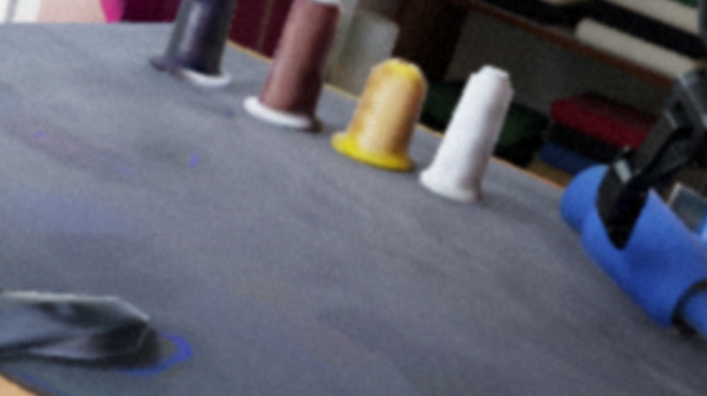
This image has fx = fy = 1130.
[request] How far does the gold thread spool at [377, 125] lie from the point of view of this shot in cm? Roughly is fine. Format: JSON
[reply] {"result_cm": 101}
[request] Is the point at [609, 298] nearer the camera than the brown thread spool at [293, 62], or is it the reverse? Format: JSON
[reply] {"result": "point at [609, 298]"}
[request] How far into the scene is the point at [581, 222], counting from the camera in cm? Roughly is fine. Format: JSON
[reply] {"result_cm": 97}
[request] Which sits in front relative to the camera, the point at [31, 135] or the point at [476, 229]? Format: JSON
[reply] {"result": "point at [31, 135]"}
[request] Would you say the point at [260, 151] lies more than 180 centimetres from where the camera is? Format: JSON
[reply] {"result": false}
